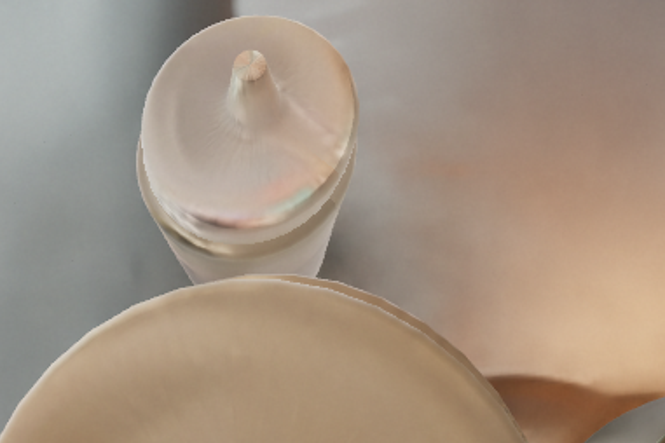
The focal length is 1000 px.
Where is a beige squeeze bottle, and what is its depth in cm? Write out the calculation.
Pixel: (246, 178)
Edges: (137, 150), (357, 150)
Apparent size = 357 - 137 = 220 px
True size: about 4.5 cm
Depth = focal length * true size / apparent size = 1000 * 4.5 / 220 = 20.5 cm
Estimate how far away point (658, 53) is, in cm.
37.7
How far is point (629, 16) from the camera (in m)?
0.381
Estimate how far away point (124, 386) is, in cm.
8.7
